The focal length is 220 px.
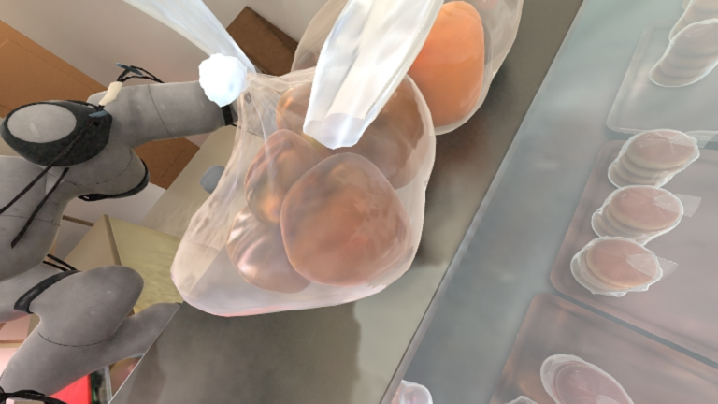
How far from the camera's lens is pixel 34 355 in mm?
387

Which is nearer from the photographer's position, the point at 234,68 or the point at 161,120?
the point at 234,68

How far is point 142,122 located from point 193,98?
10.3cm

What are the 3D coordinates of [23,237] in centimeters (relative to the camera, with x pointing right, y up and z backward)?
(-49.9, -5.2, -32.9)

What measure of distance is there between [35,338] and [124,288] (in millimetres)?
135

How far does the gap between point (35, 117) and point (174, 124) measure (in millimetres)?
171

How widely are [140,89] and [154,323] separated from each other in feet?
1.677

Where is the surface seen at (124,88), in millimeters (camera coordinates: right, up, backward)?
(-453, 220, -428)

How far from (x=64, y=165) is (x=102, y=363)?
40.1cm

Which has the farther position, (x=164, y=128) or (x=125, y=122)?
(x=164, y=128)

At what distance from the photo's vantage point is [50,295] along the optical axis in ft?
1.328

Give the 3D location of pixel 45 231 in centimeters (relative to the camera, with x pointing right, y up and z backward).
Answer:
(-50.3, -4.7, -35.5)

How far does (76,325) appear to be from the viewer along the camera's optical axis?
0.404 meters

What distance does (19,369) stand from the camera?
0.382 meters

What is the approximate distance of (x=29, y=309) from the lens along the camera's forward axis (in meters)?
0.398

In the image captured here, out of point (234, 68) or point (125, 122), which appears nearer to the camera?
point (234, 68)

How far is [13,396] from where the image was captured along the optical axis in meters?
0.301

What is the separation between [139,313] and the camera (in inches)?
21.15

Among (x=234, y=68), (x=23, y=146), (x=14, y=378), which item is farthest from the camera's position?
(x=14, y=378)

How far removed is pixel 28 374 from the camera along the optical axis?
383 mm

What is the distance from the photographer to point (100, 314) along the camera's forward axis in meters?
0.421

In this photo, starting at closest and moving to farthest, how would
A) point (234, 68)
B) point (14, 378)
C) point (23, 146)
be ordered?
point (234, 68) < point (23, 146) < point (14, 378)

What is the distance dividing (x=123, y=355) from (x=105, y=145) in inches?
17.33
